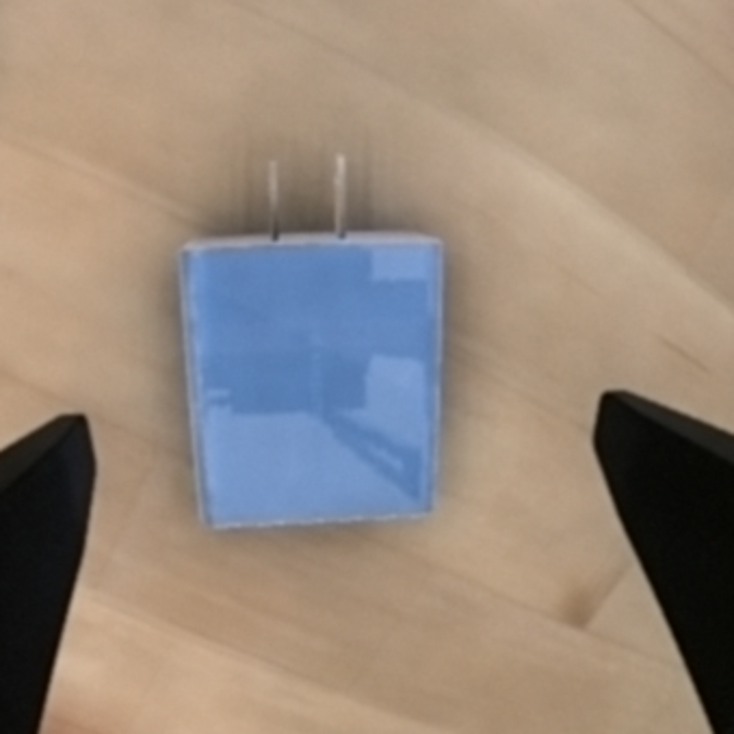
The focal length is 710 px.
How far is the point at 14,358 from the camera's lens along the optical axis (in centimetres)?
14.8

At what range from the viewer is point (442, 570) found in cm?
17.7

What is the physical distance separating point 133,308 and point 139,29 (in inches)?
2.40

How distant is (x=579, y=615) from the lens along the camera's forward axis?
188 mm

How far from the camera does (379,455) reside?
0.136 m

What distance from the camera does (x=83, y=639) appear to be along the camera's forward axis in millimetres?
168

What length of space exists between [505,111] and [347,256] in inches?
2.21

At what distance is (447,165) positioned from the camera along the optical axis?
0.151m

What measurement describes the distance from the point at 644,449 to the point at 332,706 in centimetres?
13.1

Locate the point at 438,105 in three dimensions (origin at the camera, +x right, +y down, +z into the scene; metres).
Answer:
(0.016, -0.057, 0.148)

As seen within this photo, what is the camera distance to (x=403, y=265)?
12.7cm

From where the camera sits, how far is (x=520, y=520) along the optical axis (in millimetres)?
177

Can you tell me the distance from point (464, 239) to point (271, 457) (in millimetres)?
65

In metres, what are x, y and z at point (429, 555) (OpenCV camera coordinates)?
(0.016, 0.047, 0.176)

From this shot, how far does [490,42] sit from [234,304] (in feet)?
0.268

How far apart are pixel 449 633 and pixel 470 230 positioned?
0.346 feet

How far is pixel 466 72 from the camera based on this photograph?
0.147 m

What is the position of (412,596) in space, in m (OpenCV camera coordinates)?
(0.012, 0.059, 0.178)
